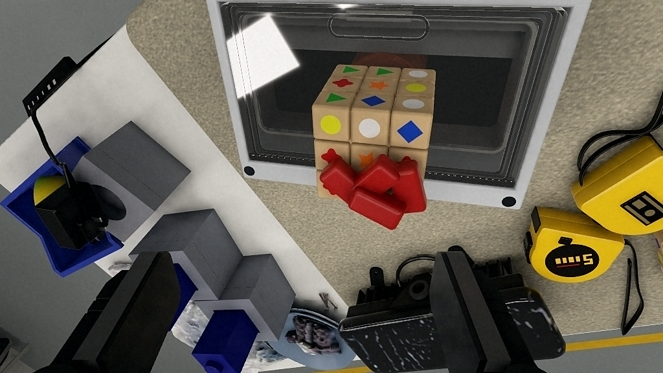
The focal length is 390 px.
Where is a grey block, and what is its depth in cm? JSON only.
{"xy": [272, 307], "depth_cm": 53.5}
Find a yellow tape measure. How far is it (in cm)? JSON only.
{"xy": [572, 237], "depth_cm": 32.3}
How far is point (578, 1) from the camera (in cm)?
17.2
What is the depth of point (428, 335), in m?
0.40
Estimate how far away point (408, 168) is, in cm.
17.0
